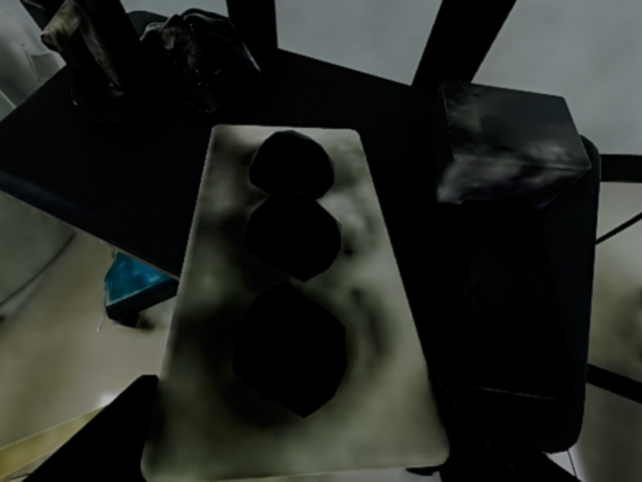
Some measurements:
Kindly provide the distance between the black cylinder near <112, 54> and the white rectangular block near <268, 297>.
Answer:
Best guess: 9.4 inches.
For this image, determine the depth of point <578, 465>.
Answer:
It's about 27.2 inches away.
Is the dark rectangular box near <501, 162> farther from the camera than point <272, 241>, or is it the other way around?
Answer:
the dark rectangular box near <501, 162>
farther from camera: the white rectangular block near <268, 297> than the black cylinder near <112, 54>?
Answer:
no
